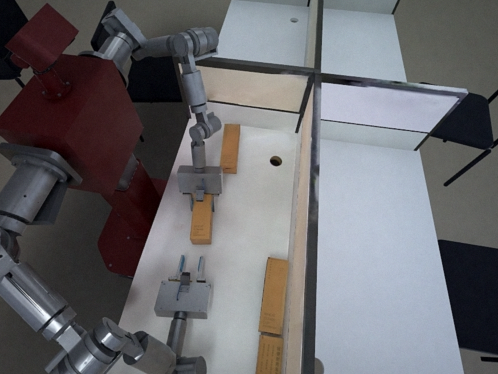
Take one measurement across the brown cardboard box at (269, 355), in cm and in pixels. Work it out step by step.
Actual span ≈ 6.7 cm
Opposite edges: (257, 354), (281, 356)
Span in the image = √((281 − 257)² + (356 − 354)²) = 24 px
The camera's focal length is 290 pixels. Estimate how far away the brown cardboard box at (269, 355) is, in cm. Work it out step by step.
Distance = focal length × actual span / span in the image = 290 × 6.7 / 24 = 81.0 cm
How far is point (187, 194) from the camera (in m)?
0.992
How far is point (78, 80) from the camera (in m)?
0.729
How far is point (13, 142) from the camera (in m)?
0.692
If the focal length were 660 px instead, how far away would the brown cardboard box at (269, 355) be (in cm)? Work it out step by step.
Distance = focal length × actual span / span in the image = 660 × 6.7 / 24 = 184.2 cm
